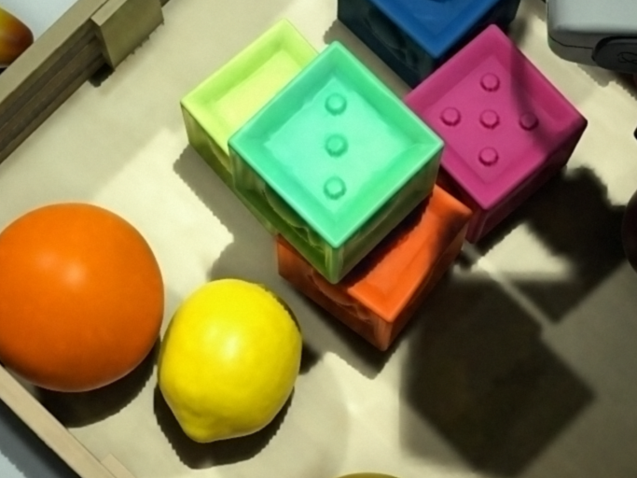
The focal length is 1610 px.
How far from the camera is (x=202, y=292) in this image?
1.982 feet

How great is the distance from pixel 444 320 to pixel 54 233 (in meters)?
0.161

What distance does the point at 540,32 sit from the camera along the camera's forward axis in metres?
0.675

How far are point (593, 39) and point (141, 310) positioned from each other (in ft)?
0.834

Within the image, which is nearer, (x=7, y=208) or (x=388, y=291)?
(x=388, y=291)

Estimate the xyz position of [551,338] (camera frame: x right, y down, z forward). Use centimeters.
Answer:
(9.3, 3.9, 64.2)

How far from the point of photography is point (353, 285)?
0.592 meters

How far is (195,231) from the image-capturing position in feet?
2.138

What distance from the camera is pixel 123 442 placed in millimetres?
630

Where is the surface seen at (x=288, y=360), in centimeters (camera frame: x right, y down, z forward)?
(-1.1, 4.5, 59.8)

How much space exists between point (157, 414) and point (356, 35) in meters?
0.177

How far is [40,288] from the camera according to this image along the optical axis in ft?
1.886

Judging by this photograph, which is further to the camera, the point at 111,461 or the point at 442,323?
the point at 442,323

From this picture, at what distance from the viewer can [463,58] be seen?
0.616 meters

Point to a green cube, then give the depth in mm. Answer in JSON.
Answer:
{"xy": [339, 201], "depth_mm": 547}

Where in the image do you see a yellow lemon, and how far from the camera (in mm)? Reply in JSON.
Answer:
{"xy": [237, 361], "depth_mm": 586}

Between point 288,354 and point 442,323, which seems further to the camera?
point 442,323

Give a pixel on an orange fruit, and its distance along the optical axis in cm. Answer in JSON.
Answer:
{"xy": [62, 282], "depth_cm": 57.4}

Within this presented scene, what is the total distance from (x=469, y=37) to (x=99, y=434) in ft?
0.702

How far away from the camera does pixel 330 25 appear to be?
0.675 m
